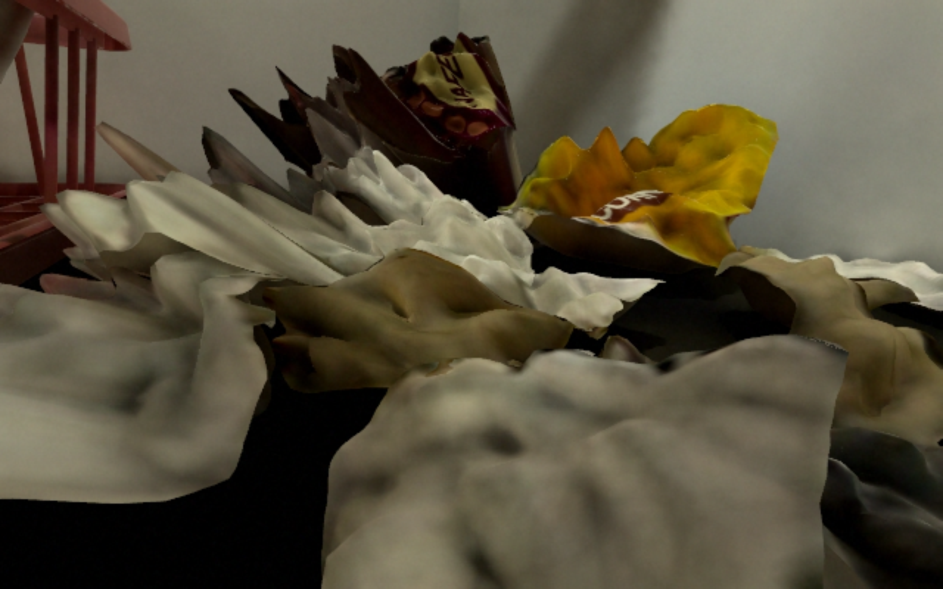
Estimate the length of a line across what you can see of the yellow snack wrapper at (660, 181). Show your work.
Real size: about 10.2 cm
Edges: (538, 161), (755, 198)
Apparent size = sqrt((755 - 538)^2 + (198 - 161)^2) = 220 px
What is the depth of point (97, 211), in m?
0.074
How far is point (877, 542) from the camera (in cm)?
5.8
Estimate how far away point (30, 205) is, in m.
0.223
